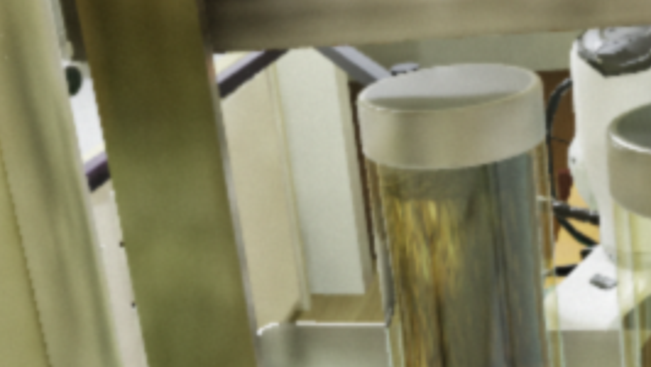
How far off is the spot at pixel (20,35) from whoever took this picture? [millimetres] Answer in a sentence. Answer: In this image, the depth of the spot at pixel (20,35) is roughly 241 mm.
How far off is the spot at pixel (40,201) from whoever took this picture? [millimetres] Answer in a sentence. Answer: In this image, the depth of the spot at pixel (40,201) is roughly 247 mm.
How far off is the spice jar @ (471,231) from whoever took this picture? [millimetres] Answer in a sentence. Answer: In this image, the depth of the spice jar @ (471,231) is roughly 268 mm.
